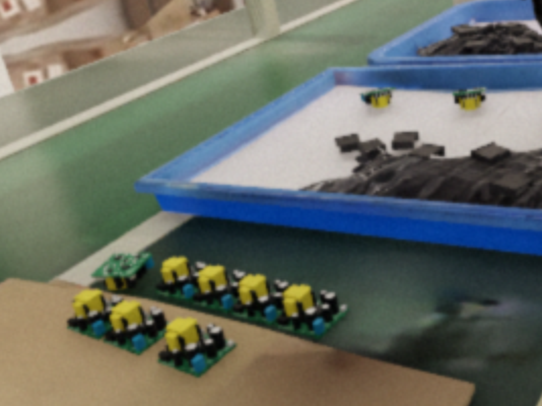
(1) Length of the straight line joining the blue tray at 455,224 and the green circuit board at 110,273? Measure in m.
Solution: 0.249
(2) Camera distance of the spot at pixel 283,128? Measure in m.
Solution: 0.743
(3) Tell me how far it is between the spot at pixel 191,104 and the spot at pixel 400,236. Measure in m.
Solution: 0.572
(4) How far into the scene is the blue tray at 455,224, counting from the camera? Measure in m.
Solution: 0.451
